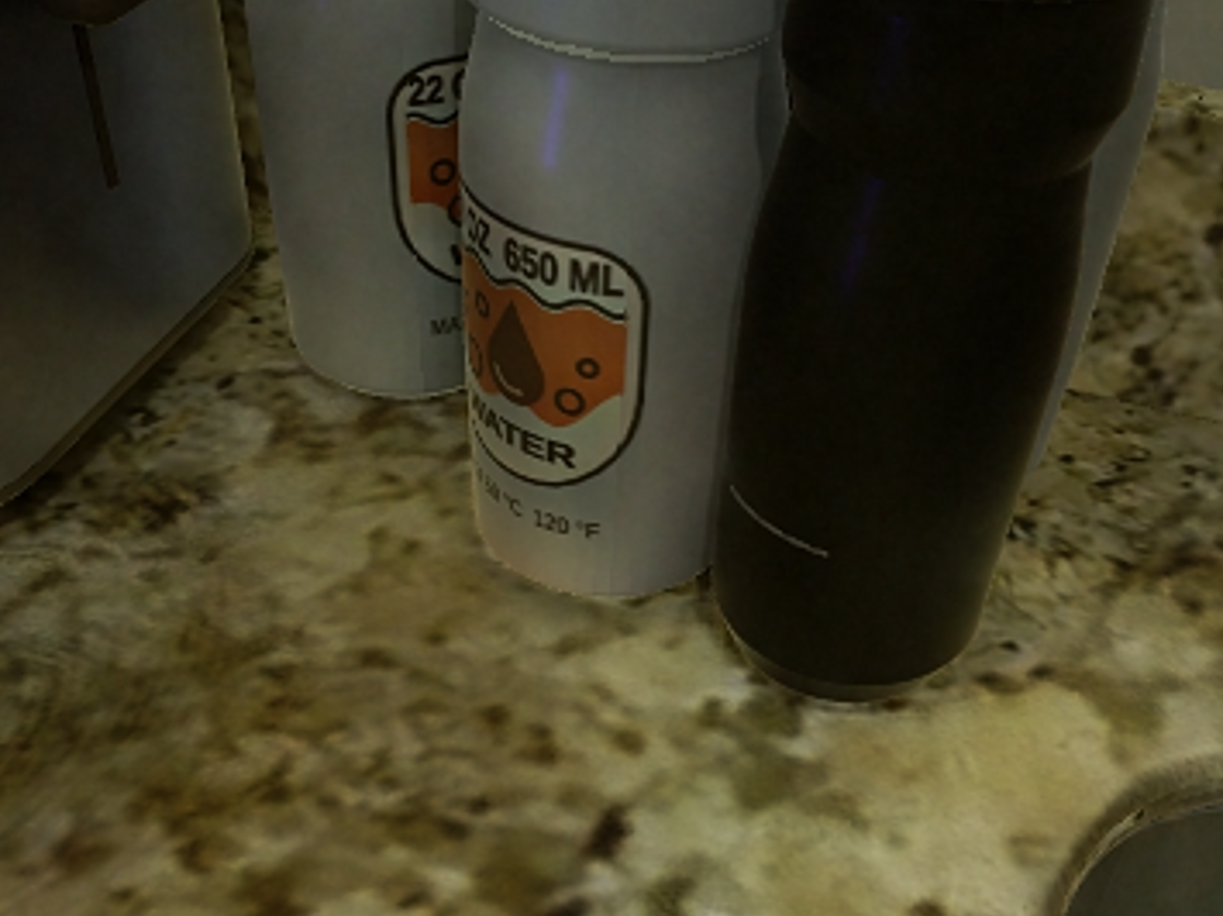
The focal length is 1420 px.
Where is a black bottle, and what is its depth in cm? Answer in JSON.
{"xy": [873, 225], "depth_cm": 27.4}
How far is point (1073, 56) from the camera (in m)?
0.248
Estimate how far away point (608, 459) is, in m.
0.347
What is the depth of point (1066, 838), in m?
0.343
